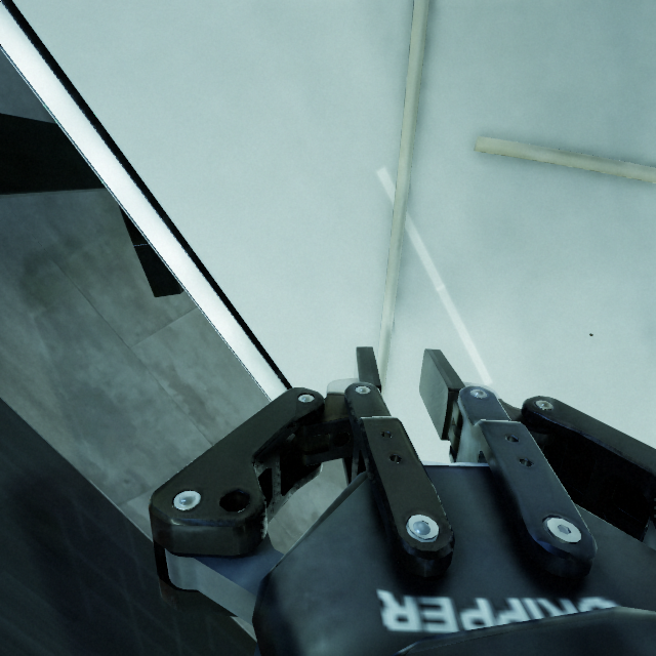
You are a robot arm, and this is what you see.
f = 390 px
Guess how far the stir stick at pixel x=414, y=100 is from the lens. -> I'd say 0.175 m.
What's the depth to the spot at pixel x=369, y=67? -> 0.173 m from the camera.
What is the distance between the stir stick at pixel x=414, y=100 and the spot at pixel x=291, y=510, measured point to point? -> ~1.460 m
I need to know: is the spot at pixel x=508, y=585 nearer the camera than the spot at pixel x=291, y=510 is? Reply YES or NO. -> YES
For this image, is the spot at pixel x=579, y=640 less than 0.019 m away from the camera? Reply YES or NO. -> NO
